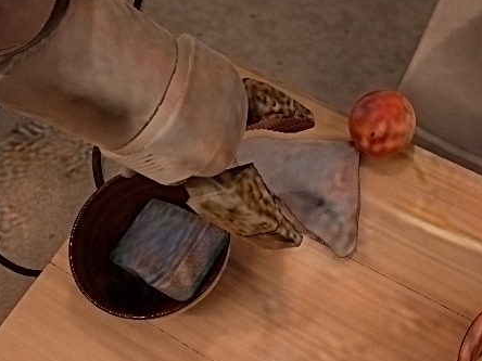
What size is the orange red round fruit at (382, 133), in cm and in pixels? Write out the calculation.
Physical span ≈ 6.9 cm
Opposite edges: (382, 90), (382, 157)
Span in pixels = 157 − 90 = 67 px
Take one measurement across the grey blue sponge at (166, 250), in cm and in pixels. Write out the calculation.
Physical span ≈ 6.9 cm
Opposite edges: (147, 282), (191, 211)
Span in pixels = √((191 − 147)² + (282 − 211)²) = 84 px
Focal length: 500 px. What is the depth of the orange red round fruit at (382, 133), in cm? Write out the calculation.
Depth = focal length × physical span / span in pixels = 500 × 6.9 / 67 = 51.5 cm
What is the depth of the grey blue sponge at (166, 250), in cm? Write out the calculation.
Depth = focal length × physical span / span in pixels = 500 × 6.9 / 84 = 41.1 cm
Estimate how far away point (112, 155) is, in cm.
31.6
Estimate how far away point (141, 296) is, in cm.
48.5
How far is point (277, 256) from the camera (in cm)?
51.7
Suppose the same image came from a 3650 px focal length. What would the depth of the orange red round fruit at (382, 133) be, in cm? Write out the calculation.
Depth = focal length × physical span / span in pixels = 3650 × 6.9 / 67 = 375.9 cm
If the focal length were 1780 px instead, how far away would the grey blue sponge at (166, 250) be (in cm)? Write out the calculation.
Depth = focal length × physical span / span in pixels = 1780 × 6.9 / 84 = 146.2 cm
